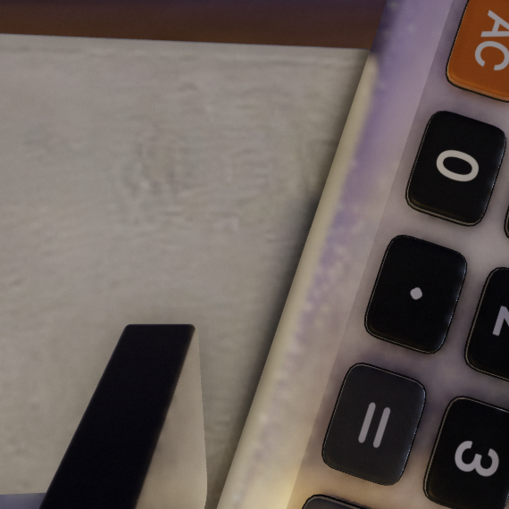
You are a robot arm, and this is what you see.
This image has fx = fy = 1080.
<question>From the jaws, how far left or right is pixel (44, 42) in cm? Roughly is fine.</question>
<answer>5 to the left</answer>
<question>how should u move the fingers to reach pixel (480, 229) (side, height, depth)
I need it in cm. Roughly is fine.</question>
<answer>2 to the right, 1 up, 3 forward</answer>
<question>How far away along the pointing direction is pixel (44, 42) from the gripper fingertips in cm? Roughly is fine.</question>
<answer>5</answer>
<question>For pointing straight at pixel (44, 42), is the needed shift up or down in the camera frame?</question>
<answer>up</answer>
